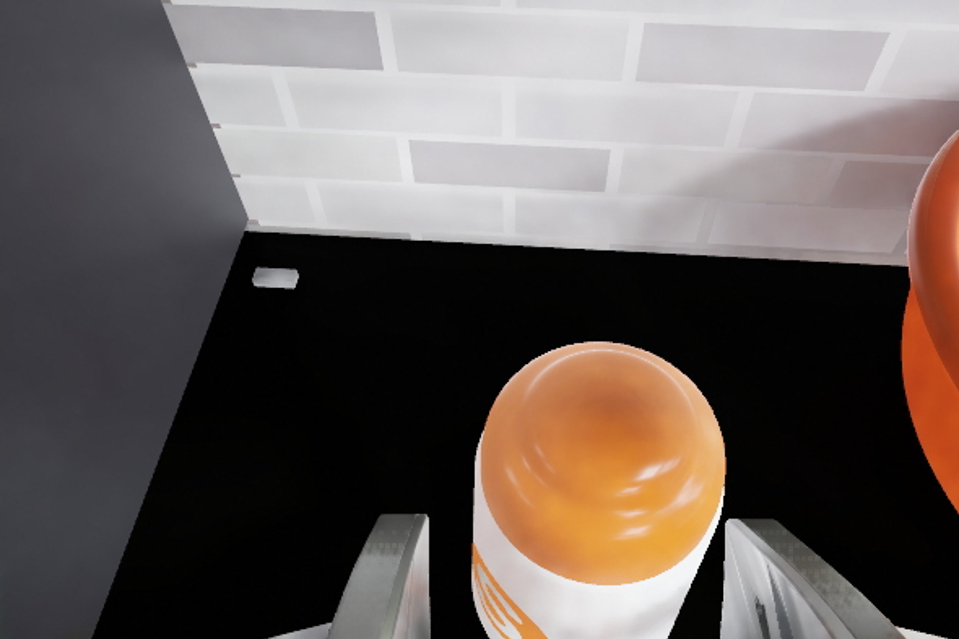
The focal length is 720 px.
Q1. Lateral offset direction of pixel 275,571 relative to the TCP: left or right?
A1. left

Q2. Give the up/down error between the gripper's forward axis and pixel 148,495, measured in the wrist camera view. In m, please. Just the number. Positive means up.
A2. +0.001

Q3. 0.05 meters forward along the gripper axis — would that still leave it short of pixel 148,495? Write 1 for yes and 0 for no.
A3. 0

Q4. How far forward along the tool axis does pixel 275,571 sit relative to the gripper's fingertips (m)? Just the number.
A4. 0.022

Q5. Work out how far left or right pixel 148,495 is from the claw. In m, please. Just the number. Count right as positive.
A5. -0.078

